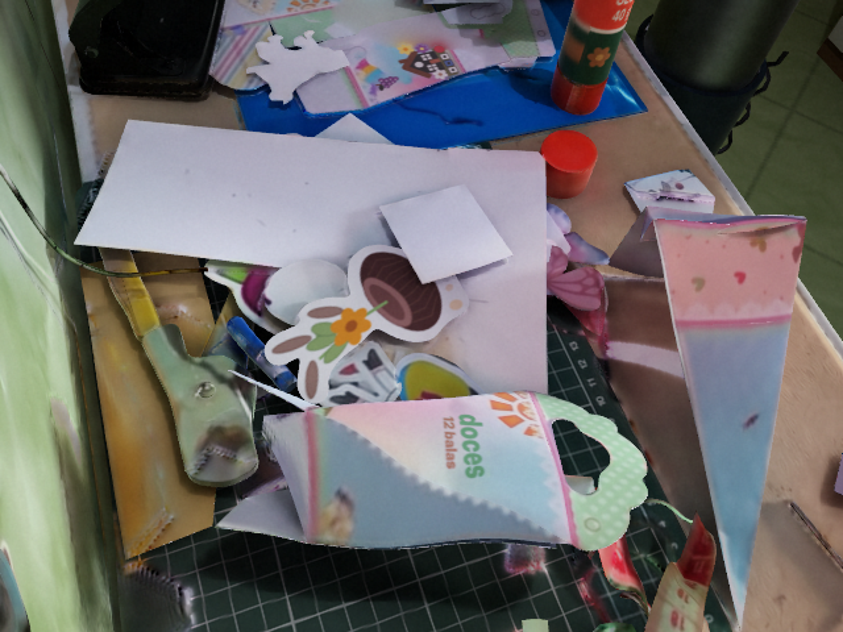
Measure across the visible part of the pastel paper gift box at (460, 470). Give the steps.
Physical size ~ 12.9 cm
Edges: (276, 458), (644, 482)
Size in the image = sqrt((644 - 276)**2 + (482 - 458)**2) = 369 px
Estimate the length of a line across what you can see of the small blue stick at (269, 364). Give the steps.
Physical size ~ 4.2 cm
Edges: (229, 319), (292, 389)
Size in the image = sqrt((292 - 229)**2 + (389 - 319)**2) = 94 px
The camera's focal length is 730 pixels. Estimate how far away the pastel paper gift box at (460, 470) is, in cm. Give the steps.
Distance from the camera = focal length * physical size / size in the image = 730 * 12.9 / 369 = 25.5 cm
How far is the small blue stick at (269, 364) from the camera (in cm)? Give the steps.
Distance from the camera = focal length * physical size / size in the image = 730 * 4.2 / 94 = 32.6 cm
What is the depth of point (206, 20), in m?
0.438
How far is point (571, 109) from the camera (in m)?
0.437
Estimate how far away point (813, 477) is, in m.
0.335
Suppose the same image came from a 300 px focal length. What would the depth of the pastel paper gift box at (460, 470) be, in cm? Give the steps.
Distance from the camera = focal length * physical size / size in the image = 300 * 12.9 / 369 = 10.5 cm
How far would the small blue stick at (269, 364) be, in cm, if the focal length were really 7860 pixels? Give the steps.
Distance from the camera = focal length * physical size / size in the image = 7860 * 4.2 / 94 = 351.2 cm
